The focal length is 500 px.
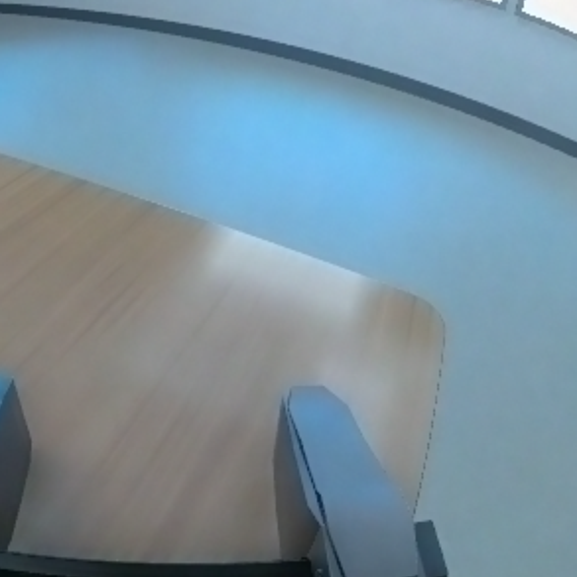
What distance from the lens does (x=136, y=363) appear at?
0.127 m

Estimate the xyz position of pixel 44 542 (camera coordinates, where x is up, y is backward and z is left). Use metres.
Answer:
(-0.053, -0.085, 0.047)

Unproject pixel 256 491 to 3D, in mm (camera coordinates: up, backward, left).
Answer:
(-46, -107, 6)

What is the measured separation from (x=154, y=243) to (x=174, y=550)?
105 millimetres

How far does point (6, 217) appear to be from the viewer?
0.162 metres

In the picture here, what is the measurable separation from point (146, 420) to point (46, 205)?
103 millimetres

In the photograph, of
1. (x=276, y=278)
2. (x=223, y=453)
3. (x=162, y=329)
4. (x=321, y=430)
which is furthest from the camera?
(x=276, y=278)

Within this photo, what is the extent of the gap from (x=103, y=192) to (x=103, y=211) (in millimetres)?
15

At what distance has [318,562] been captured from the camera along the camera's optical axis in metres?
0.067

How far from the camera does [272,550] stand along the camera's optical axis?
97mm

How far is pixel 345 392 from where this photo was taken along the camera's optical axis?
0.442 feet

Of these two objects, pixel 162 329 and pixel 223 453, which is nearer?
pixel 223 453

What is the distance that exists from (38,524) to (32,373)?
43mm

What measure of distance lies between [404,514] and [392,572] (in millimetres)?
10

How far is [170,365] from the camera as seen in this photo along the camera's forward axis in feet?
0.423

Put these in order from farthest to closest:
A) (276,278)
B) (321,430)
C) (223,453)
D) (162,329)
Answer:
(276,278) > (162,329) > (223,453) > (321,430)

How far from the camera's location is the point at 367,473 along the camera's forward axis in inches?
3.04

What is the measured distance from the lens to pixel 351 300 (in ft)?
0.541

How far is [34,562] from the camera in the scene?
0.203 ft

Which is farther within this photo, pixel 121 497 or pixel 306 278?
pixel 306 278

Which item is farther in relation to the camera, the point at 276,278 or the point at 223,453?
the point at 276,278

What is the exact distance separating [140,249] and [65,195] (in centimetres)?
4.6

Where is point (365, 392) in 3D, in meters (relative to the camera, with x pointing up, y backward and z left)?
(-0.028, -0.136, -0.022)
